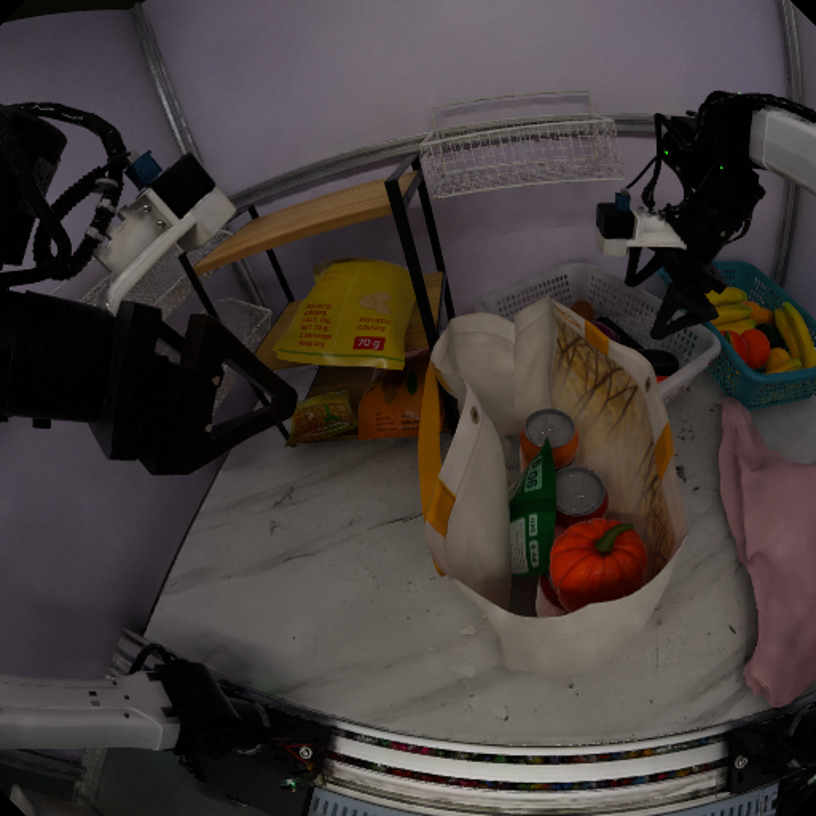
Input: Determine whether the yellow snack bag at (349, 305) is narrower than 7 centimeters. Reply YES or NO.
Output: NO
Input: closest to cam between the white plastic basket at (576, 287) and the white cloth bag at (627, 451)?
Output: That's the white cloth bag.
Input: Roughly how far is the teal plastic basket at (796, 378) from the white wire basket at (593, 121) in the actual scene? (in centimetres)
Output: About 43.2 centimeters, straight-line.
